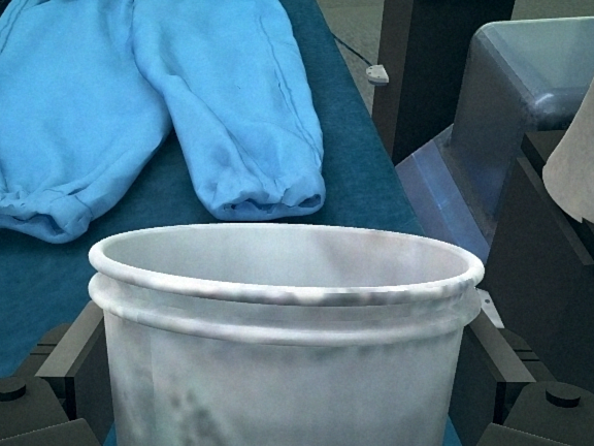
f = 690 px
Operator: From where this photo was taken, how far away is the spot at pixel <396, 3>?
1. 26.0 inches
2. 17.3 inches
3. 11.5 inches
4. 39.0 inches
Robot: 4
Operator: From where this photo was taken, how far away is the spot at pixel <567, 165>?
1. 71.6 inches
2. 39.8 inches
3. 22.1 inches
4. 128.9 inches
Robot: 3
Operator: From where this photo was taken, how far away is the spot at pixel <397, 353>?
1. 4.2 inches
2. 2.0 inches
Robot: 1
